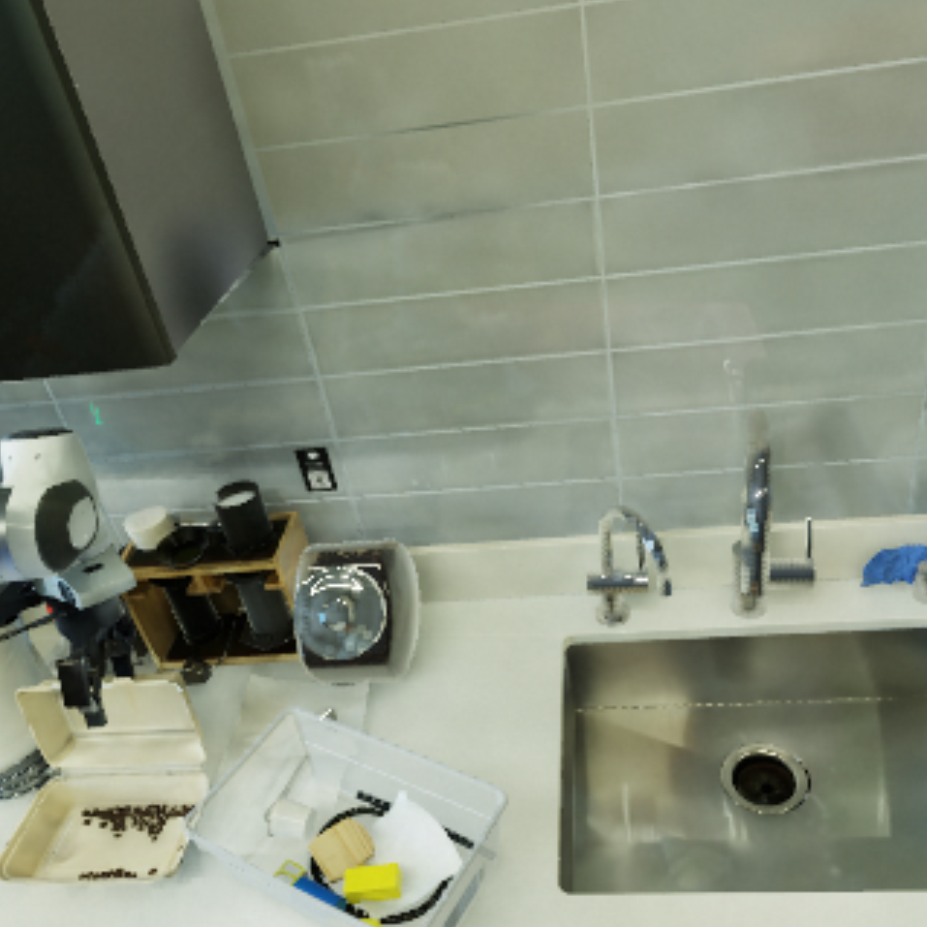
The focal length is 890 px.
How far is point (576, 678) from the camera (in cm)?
137.9
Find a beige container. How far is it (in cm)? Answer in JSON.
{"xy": [129, 777], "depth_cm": 117.3}
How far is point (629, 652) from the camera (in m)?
1.338
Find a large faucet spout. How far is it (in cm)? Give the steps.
Location: (759, 507)
Edges: (757, 410), (757, 597)
Apparent span = 597 − 410 = 187 px
Physical span ≈ 21.8 cm
Depth = focal length × physical span ÷ apparent span = 890 × 21.8 ÷ 187 = 103.8 cm
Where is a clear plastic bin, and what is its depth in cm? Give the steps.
Location: (271, 771)
Edges: (235, 762), (479, 893)
Apparent span = √((479 − 235)² + (893 − 762)²) = 277 px
Physical span ≈ 33.1 cm
Depth = focal length × physical span ÷ apparent span = 890 × 33.1 ÷ 277 = 106.4 cm
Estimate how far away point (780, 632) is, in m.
1.293
